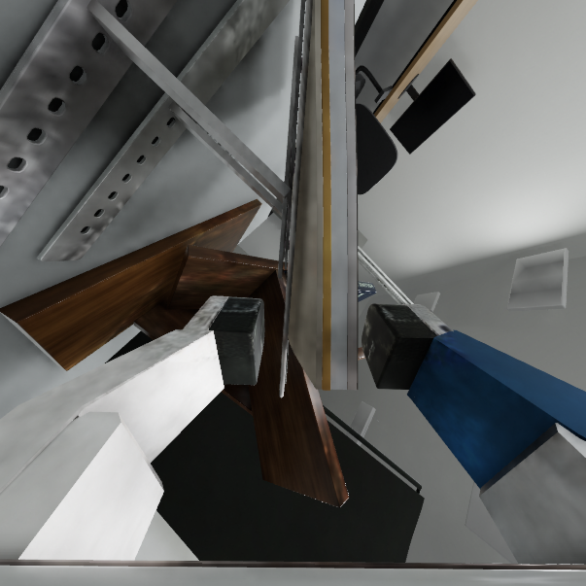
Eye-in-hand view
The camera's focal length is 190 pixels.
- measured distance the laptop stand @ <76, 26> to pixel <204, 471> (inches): 28.2
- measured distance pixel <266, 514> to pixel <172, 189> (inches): 30.9
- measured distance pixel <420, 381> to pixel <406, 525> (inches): 42.4
